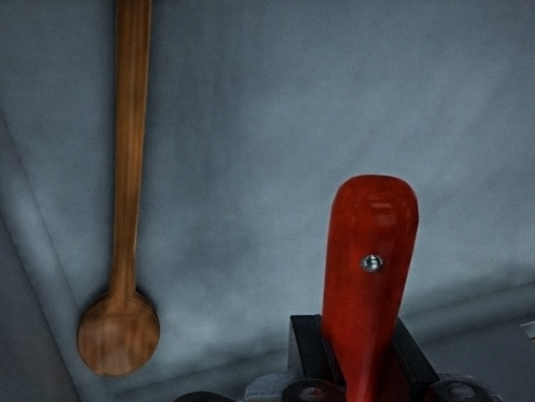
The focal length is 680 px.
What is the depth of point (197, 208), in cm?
33.3
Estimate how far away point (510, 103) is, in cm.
33.7
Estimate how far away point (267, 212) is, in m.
0.342
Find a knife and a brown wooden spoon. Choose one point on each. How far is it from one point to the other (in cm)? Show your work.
Knife: at (386, 220), depth ≈ 12.8 cm
Brown wooden spoon: at (124, 343), depth ≈ 36.1 cm
Difference in the image plane ≈ 10.9 cm
Depth difference = 36.1 − 12.8 = 23.3 cm
Straight-line distance = √(difference in the image plane² + depth difference²) = √(10.9² + 23.3²) = 25.7 cm
